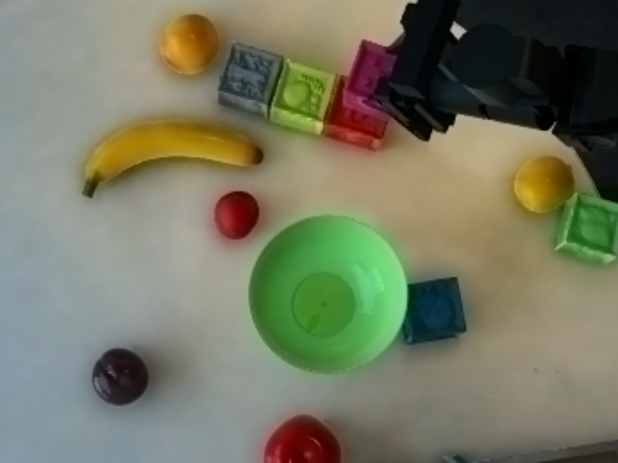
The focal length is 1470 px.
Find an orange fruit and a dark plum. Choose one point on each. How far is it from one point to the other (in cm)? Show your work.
Orange fruit: at (190, 47), depth ≈ 147.3 cm
Dark plum: at (118, 365), depth ≈ 139.7 cm
Difference in the image plane ≈ 31.2 cm
Depth difference = 147.3 − 139.7 = 7.6 cm
Straight-line distance = √(difference in the image plane² + depth difference²) = √(31.2² + 7.6²) = 32.1 cm
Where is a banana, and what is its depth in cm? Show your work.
Position in the image: (195, 136)
Edges: (85, 166), (241, 135)
Apparent span = √((241 − 85)² + (166 − 135)²) = 159 px
True span ≈ 15.8 cm
Distance from the camera = focal length × true span ÷ apparent span = 1470 × 15.8 ÷ 159 = 146.1 cm
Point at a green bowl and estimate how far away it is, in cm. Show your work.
Position in the image: (324, 274)
Edges: (327, 214), (327, 374)
Apparent span = 374 − 214 = 160 px
True span ≈ 15.3 cm
Distance from the camera = focal length × true span ÷ apparent span = 1470 × 15.3 ÷ 160 = 140.6 cm
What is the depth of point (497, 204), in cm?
151.4
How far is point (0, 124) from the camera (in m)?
1.498
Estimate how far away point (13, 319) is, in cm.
145.2
